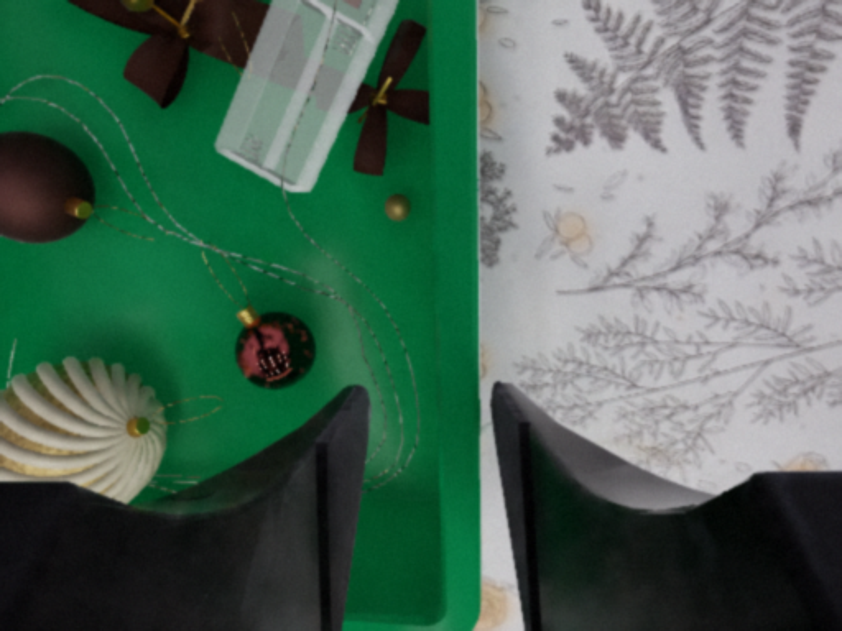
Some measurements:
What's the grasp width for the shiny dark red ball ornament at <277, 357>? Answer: Best guess: 3 centimeters.
